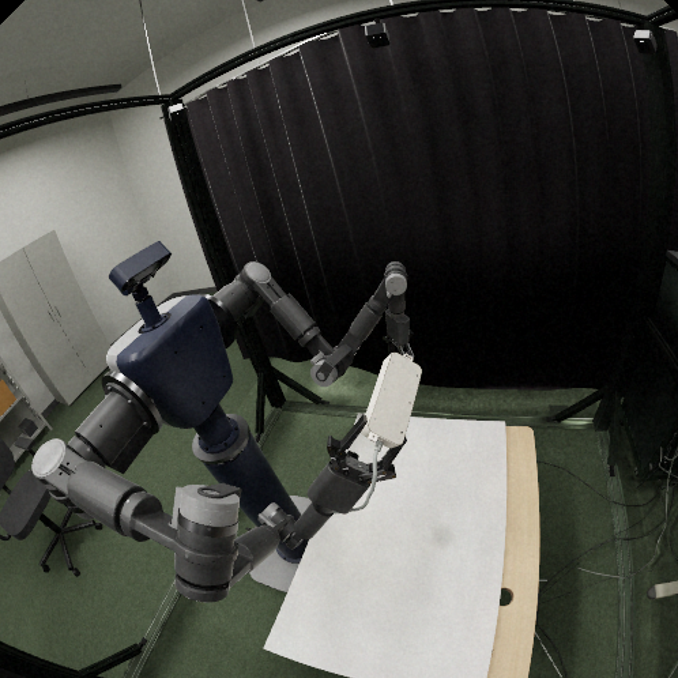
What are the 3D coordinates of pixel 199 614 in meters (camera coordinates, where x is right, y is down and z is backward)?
(-0.656, 1.252, -1.049)

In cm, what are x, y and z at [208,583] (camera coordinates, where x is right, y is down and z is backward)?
(-15.8, 28.7, -29.6)

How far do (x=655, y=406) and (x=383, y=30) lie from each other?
1.869 meters

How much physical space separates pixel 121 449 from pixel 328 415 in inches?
60.96

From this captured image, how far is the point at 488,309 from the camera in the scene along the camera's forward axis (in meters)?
1.638

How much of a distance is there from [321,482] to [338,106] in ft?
5.326

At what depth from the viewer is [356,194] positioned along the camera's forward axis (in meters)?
1.593

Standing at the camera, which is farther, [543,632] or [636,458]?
[636,458]

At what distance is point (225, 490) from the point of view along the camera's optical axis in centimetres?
37.4

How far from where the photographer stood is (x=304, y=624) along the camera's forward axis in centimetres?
55.5

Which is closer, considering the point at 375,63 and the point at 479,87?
the point at 479,87

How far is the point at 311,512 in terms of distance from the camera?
56.8 cm

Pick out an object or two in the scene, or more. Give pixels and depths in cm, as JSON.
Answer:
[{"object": "white power strip", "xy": [385, 422], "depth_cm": 51.6}]

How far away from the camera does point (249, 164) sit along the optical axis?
5.864 ft

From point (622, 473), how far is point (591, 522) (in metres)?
0.361

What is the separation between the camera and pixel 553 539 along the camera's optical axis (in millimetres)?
1038

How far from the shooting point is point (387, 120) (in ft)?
4.242

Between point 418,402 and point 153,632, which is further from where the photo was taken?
point 418,402
